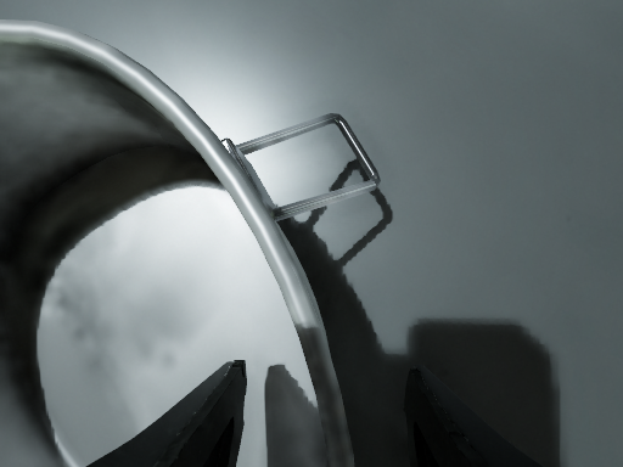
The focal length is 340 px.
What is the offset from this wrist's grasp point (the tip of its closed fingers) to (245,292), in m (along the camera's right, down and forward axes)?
(-0.027, -0.021, 0.026)

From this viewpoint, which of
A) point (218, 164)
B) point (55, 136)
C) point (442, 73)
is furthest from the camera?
point (442, 73)

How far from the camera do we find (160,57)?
136 mm

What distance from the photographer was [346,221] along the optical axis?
0.411ft

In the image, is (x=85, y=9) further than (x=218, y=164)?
Yes

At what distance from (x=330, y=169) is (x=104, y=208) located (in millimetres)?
87

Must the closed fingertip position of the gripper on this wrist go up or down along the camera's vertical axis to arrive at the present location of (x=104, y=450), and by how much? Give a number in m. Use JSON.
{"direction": "down", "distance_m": 0.035}

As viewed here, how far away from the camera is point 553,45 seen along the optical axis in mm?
128

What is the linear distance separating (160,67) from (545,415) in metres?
0.193

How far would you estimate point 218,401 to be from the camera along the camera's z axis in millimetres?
72

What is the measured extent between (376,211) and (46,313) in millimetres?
129

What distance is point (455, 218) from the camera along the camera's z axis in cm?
12.3

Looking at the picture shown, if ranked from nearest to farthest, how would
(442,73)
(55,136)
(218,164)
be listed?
1. (218,164)
2. (55,136)
3. (442,73)

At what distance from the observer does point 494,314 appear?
119 mm

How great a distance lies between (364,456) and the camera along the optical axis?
118mm

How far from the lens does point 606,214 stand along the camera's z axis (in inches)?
4.76

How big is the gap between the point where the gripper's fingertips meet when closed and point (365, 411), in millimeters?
36

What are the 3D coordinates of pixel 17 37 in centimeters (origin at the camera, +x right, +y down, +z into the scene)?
(-6.0, -4.0, 6.9)

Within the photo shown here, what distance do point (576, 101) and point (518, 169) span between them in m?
0.034

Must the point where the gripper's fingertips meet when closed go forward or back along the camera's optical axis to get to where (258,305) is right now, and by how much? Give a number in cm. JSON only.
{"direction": "forward", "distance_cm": 2.5}

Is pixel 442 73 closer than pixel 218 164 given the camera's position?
No

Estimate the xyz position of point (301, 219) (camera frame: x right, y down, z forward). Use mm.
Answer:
(-4, -5, 126)

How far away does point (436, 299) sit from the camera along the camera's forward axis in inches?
4.76

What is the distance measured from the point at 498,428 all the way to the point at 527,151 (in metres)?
0.100

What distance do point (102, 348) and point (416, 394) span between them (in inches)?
4.32

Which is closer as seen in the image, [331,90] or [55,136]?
[55,136]

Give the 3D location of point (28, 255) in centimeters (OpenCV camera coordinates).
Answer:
(-10.7, 0.9, 12.7)
